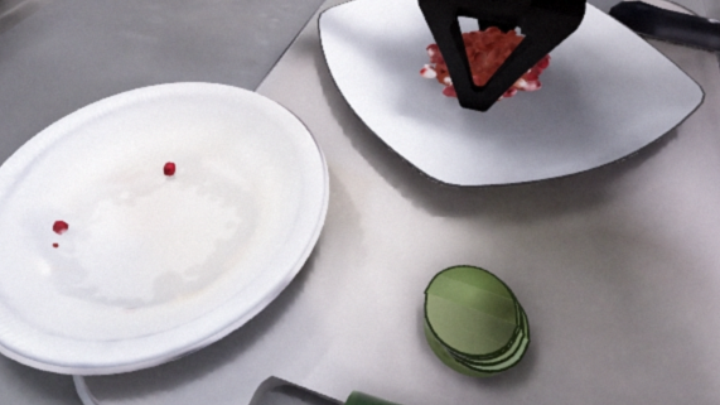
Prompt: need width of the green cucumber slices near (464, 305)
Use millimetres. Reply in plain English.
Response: That'd be about 35 mm.

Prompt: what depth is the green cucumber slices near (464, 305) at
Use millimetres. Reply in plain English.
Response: The camera is 173 mm from the green cucumber slices near (464, 305).

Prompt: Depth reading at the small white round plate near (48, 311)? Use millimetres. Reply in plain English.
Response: Roughly 172 mm from the viewpoint.

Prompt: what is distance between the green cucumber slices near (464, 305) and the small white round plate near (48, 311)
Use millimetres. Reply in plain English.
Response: 154 mm or so.

